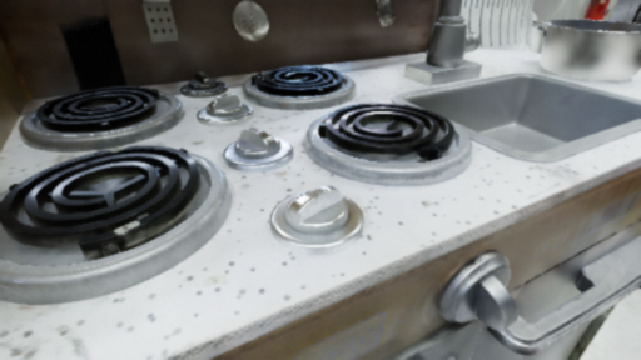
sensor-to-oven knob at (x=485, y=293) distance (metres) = 0.21
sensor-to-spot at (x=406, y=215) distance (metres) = 0.21
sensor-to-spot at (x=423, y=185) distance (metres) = 0.24
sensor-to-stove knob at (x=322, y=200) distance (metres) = 0.19
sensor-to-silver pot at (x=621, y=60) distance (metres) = 0.44
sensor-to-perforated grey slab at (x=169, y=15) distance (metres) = 0.36
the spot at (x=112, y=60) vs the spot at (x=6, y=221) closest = spot at (x=6, y=221)
